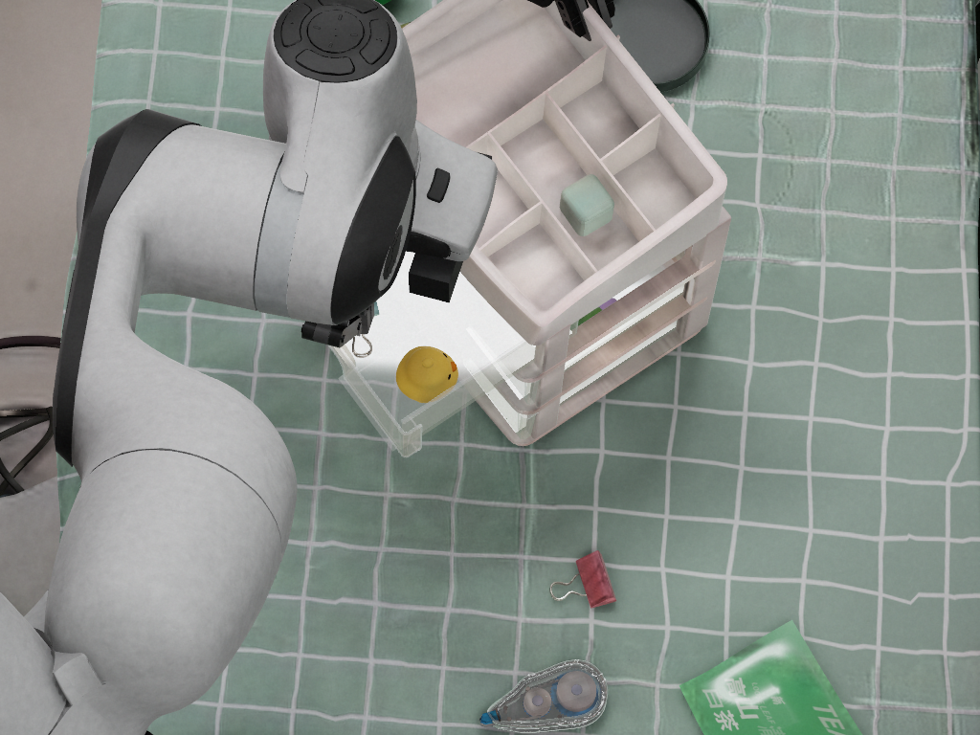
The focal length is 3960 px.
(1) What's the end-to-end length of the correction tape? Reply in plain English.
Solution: My estimate is 0.07 metres.
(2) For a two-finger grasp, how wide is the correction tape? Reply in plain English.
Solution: Close to 0.04 metres.
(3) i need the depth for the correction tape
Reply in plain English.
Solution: It's roughly 2.59 metres from the lens.
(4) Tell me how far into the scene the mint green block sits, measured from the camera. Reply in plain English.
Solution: Estimated at 2.49 metres.
